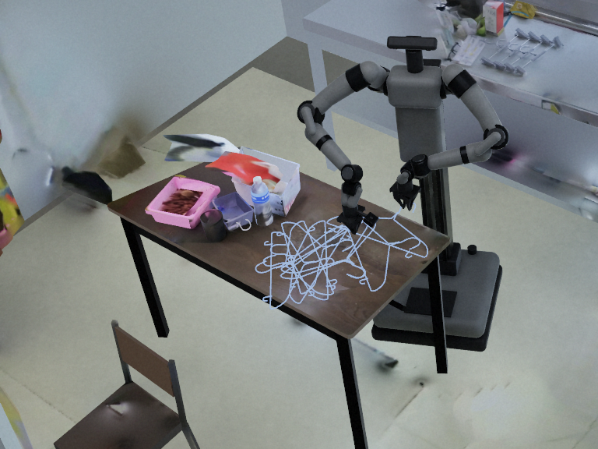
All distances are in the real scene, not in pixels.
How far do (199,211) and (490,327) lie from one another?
132.6 centimetres

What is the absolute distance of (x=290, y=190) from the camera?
4573 mm

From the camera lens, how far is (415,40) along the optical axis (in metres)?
4.122

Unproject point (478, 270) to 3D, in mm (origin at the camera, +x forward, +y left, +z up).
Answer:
(4988, -768, -198)

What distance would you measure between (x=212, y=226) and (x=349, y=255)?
21.36 inches

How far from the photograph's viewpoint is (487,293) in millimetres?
4891

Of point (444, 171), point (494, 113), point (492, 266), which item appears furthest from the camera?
point (492, 266)

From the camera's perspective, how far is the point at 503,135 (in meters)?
4.049

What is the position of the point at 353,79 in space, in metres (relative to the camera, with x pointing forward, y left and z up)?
(4.181, -0.194, 0.518)

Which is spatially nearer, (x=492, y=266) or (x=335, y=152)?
(x=335, y=152)

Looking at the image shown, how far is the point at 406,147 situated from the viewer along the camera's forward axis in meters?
4.430

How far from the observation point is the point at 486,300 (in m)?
4.865

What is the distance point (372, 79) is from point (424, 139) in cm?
35.0

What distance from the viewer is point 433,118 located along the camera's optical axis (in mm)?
4301

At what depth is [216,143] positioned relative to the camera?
16.255 ft

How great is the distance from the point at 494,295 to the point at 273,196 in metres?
1.132

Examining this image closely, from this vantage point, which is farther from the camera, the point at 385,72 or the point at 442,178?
the point at 442,178

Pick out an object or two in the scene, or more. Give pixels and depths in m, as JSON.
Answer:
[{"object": "pink basket", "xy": [181, 194], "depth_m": 4.700}, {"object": "purple tub", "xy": [231, 208], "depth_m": 4.645}, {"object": "water bottle", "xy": [263, 207], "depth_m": 4.477}, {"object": "dark cup", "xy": [216, 226], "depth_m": 4.462}]
